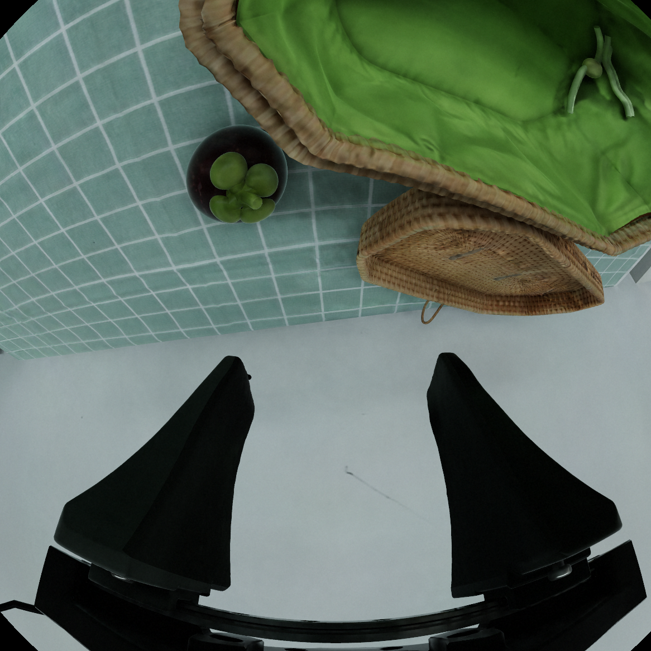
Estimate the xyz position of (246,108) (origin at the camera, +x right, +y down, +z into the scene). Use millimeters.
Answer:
(-22, -60, 67)

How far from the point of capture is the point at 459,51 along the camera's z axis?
102 mm

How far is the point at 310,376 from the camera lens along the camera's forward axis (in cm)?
35.6

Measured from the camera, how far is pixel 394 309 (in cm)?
38.0

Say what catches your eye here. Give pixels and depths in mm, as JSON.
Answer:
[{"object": "dark purple mangosteen fruit", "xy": [218, 172], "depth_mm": 133}]

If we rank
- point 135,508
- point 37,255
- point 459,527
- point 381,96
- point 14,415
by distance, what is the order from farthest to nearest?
point 14,415, point 37,255, point 381,96, point 459,527, point 135,508

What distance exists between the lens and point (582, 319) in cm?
36.1

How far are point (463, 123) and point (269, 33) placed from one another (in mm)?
98

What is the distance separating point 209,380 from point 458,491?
0.251 feet

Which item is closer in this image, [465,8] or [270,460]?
[465,8]

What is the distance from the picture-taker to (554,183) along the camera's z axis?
0.115 meters

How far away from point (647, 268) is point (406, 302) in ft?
1.767

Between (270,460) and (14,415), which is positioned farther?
(14,415)

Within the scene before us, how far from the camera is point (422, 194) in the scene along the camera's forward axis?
6.05 inches

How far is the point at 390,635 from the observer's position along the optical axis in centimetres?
3.6

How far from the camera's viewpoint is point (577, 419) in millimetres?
291

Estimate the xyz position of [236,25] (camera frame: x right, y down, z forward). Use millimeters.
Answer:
(-20, -64, 41)

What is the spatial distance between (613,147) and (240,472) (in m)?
0.445
